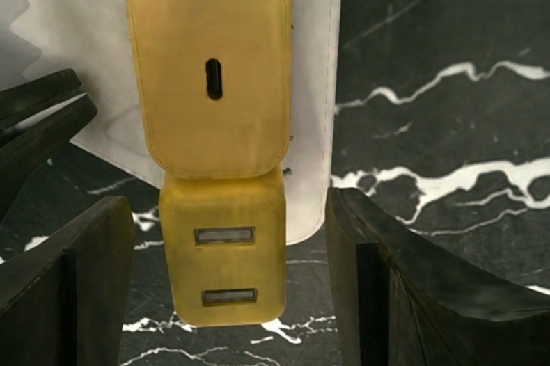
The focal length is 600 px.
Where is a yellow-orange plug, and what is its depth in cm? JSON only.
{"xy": [237, 53], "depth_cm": 10.6}
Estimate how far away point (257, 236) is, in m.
0.127
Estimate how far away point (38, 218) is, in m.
0.246
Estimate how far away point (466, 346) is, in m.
0.066
